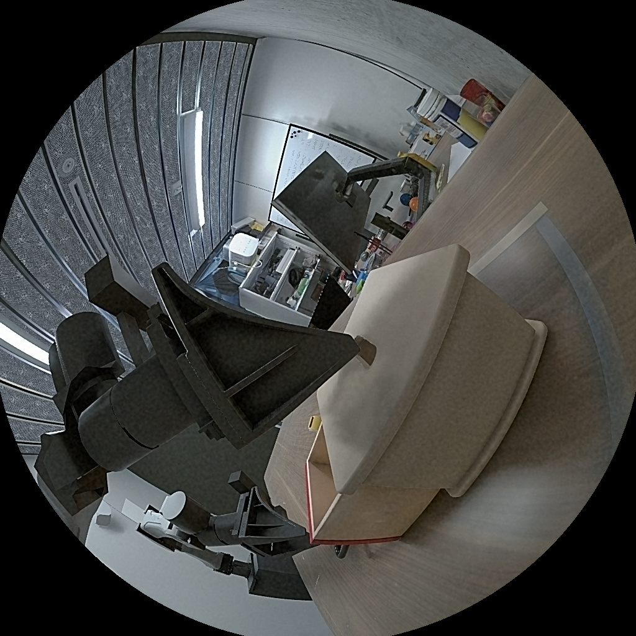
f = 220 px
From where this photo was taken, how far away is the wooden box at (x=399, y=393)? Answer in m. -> 0.096
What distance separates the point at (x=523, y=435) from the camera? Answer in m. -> 0.093
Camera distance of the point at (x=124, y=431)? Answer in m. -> 0.093
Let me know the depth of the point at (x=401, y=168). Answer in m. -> 0.548
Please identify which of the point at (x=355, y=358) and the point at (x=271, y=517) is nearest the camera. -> point at (x=355, y=358)
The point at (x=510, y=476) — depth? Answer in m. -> 0.085
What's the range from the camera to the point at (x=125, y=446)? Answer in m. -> 0.092
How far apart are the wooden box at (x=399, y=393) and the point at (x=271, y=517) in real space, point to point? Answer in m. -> 0.280
